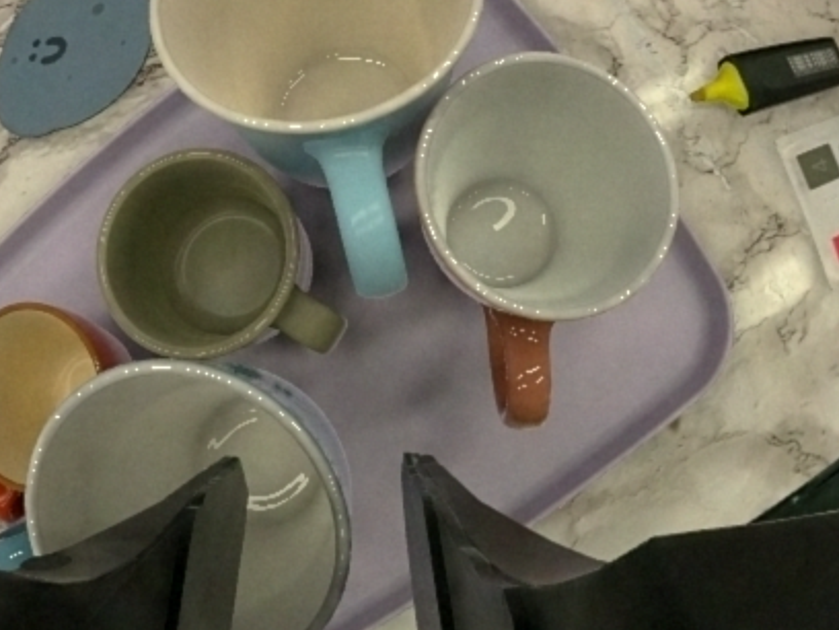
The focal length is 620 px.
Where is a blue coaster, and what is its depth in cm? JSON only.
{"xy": [97, 50], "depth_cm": 23.2}
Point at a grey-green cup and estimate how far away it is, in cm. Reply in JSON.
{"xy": [190, 227], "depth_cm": 22.8}
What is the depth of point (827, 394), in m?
0.23
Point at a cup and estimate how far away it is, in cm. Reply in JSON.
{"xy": [531, 165], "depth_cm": 20.2}
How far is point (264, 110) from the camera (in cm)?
21.5
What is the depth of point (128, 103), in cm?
23.6
